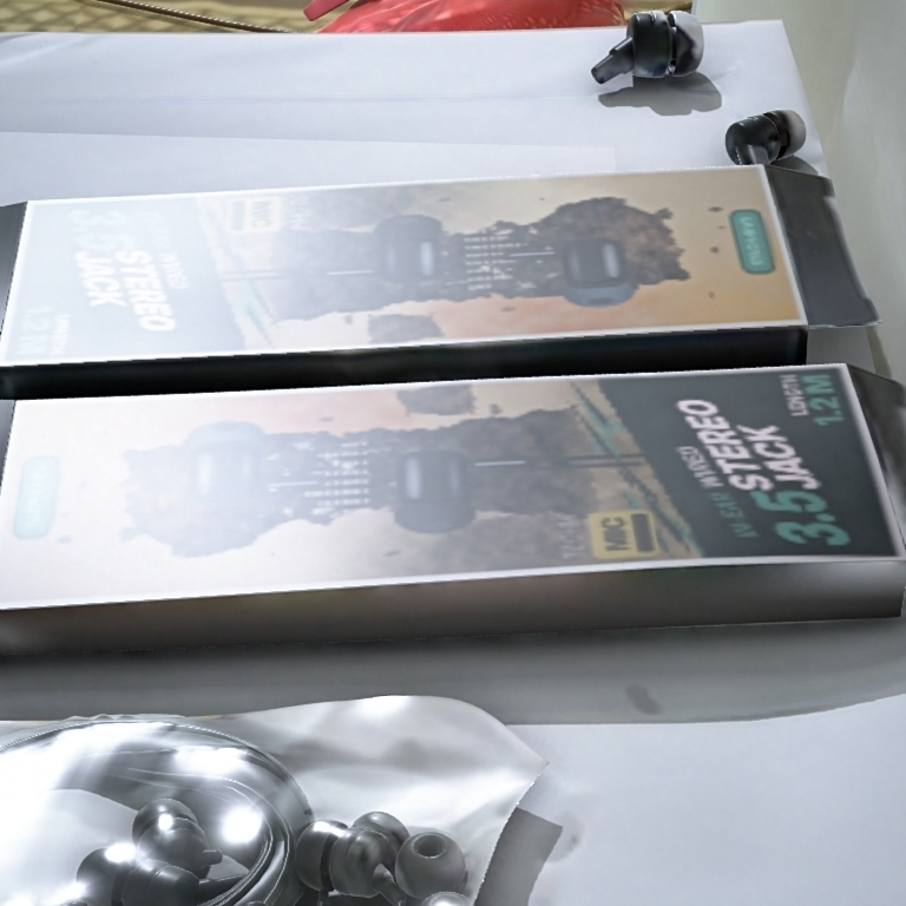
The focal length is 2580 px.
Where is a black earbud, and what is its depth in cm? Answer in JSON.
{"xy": [676, 35], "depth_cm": 70.1}
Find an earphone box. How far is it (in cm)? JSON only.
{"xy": [352, 560], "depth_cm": 50.5}
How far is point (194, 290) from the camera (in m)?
0.588
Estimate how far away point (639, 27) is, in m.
0.696
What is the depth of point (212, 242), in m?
0.604
